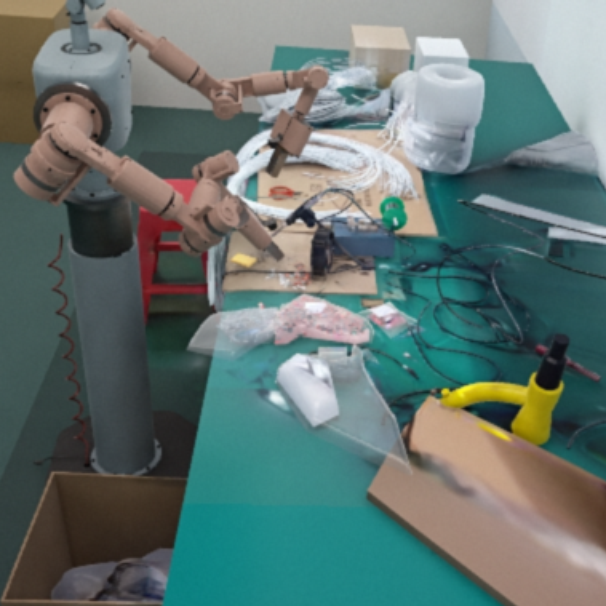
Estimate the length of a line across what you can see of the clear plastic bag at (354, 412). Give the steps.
Real size ≈ 17.4 cm
Opposite edges: (312, 434), (383, 399)
Size in pixels = √((383 - 312)² + (434 - 399)²) = 79 px
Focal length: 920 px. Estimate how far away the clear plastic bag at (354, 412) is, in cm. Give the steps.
Depth = focal length × real size / size in pixels = 920 × 17.4 / 79 = 202.6 cm
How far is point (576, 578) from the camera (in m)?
1.705
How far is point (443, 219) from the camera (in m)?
2.866
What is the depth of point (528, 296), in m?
2.542
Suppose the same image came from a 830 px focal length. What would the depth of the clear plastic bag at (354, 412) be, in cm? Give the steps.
Depth = focal length × real size / size in pixels = 830 × 17.4 / 79 = 182.8 cm
